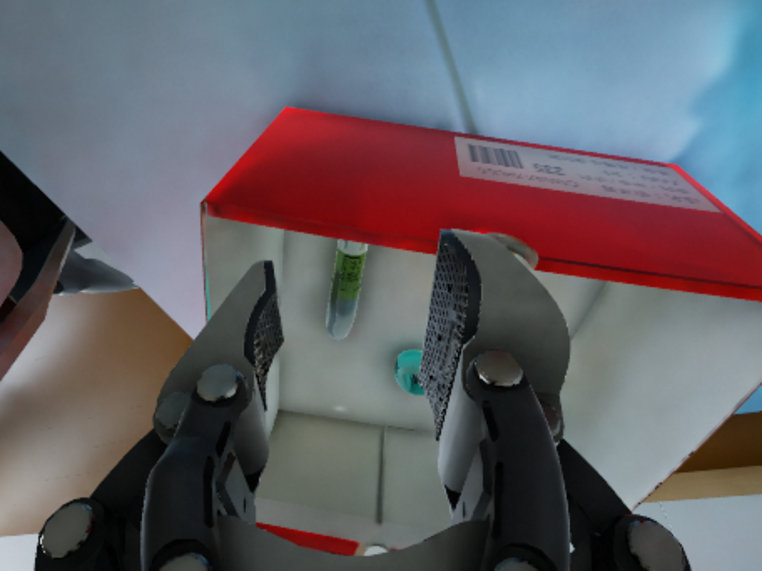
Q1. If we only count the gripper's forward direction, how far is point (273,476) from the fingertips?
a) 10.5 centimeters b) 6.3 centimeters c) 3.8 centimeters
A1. c

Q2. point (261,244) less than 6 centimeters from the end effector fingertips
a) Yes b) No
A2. b

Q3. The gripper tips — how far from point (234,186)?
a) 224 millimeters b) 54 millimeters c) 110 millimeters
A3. b

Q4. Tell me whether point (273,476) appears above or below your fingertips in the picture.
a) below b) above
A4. a

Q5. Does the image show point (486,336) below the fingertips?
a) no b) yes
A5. b

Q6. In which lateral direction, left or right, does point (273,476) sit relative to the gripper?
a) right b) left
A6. b

